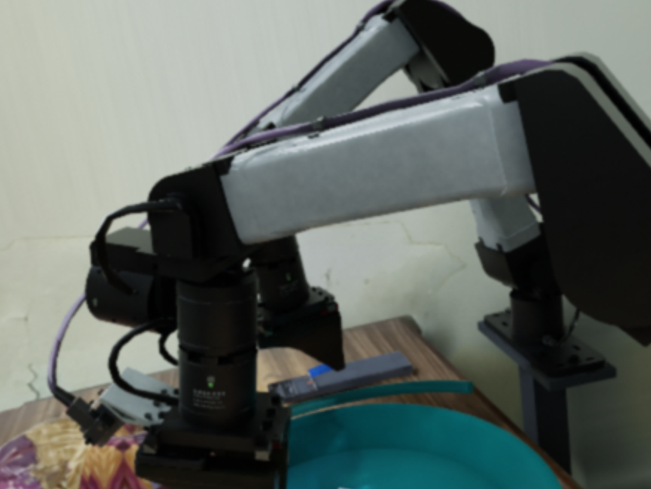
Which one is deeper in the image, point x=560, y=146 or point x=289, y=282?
point x=289, y=282
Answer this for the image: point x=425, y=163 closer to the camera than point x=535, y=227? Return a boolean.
true
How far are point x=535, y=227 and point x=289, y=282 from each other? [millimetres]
303
